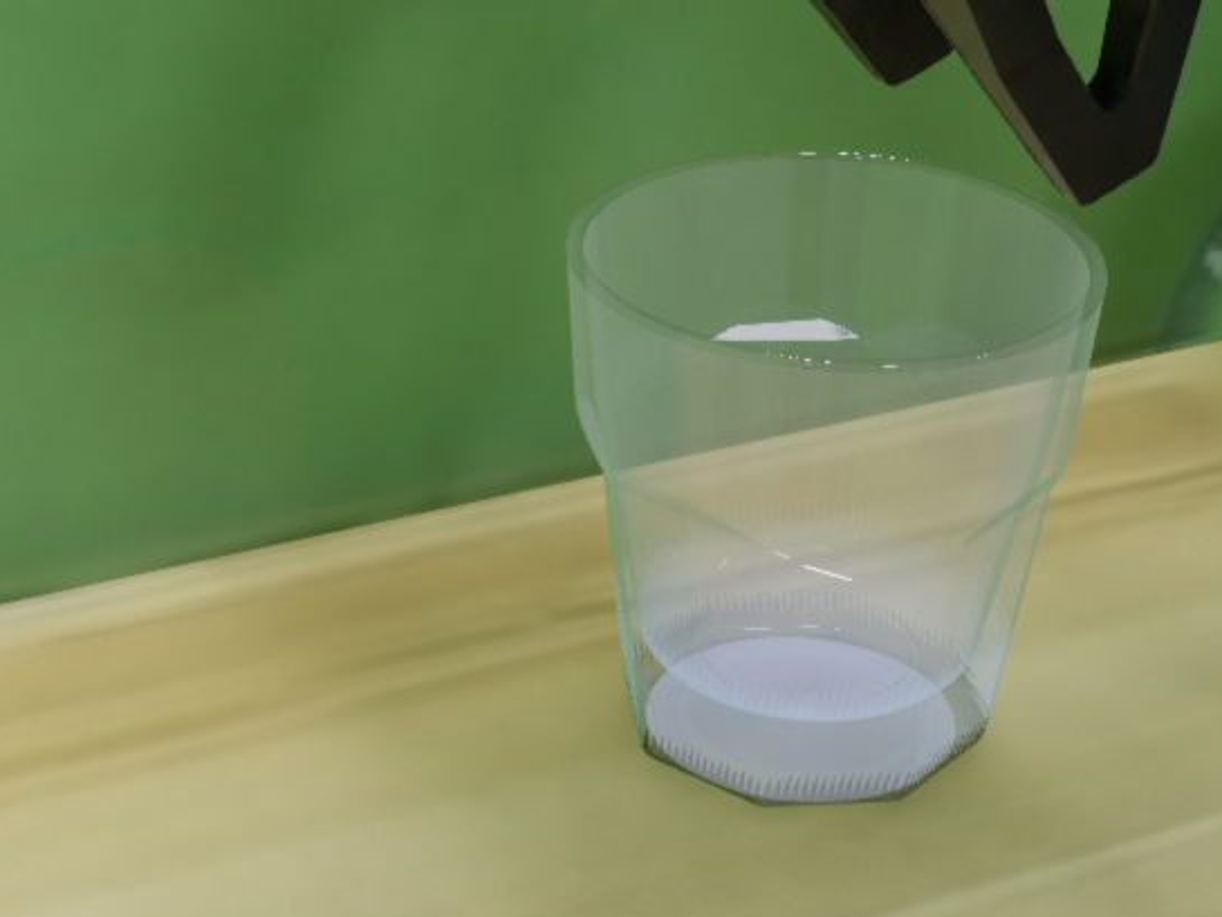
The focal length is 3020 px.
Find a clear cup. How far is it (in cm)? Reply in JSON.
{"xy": [864, 492], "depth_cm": 45.6}
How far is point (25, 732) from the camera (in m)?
0.510
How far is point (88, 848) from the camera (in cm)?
48.2
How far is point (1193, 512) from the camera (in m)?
0.598
